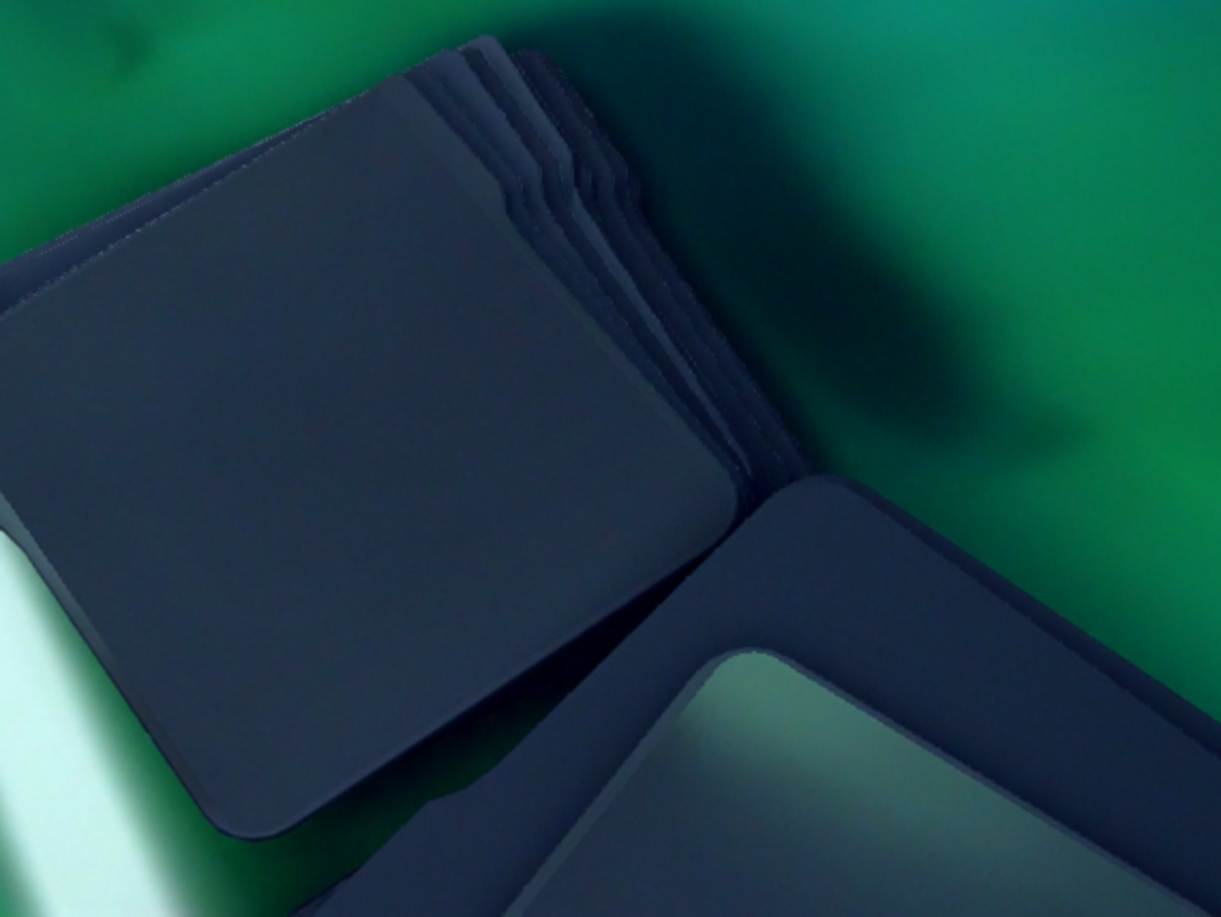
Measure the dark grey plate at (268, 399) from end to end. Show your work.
Actual size: about 12.7 cm
Edges: (70, 620), (567, 289)
Apparent size = sqrt((567 - 70)^2 + (620 - 289)^2) = 597 px
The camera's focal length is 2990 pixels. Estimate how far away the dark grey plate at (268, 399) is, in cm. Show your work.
Depth = focal length * actual size / apparent size = 2990 * 12.7 / 597 = 63.6 cm
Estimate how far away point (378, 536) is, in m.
0.61
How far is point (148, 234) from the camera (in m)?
0.67
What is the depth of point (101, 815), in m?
0.63
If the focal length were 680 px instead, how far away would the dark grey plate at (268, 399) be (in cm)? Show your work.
Depth = focal length * actual size / apparent size = 680 * 12.7 / 597 = 14.5 cm
